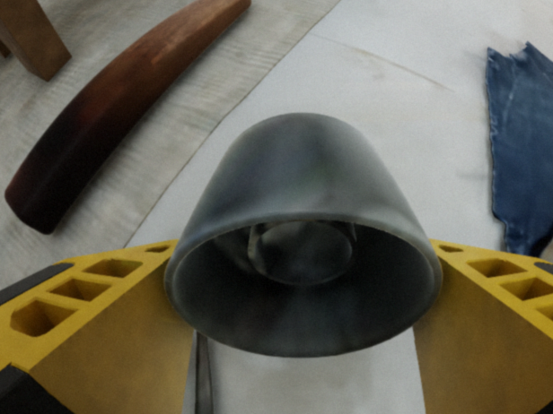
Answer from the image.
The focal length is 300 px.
1. Please tell me the depth of the small dark cup at (294, 255) as seen from the camera. Use cm. Roughly is fine. Spell it out.
Nine centimetres
2. Need the farther of the curved reddish-brown bar at (124, 93) and the dark metal dividers at (202, 357) from the camera.
The curved reddish-brown bar
3. farther from camera: point (271, 118) or point (81, 115)?
Point (81, 115)
